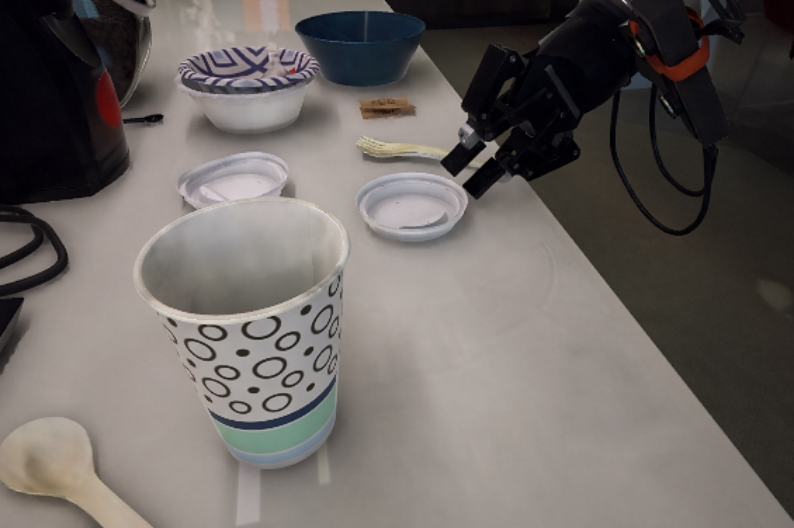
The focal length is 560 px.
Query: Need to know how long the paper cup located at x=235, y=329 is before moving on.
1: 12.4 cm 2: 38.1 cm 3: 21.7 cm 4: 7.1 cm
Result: 1: 12.4 cm
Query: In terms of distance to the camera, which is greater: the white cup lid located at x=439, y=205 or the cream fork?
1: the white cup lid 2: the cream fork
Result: 2: the cream fork
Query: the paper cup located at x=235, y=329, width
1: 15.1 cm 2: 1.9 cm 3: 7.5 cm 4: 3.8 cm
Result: 3: 7.5 cm
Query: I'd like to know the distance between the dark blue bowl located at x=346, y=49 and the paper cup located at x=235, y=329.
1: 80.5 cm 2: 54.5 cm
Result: 2: 54.5 cm
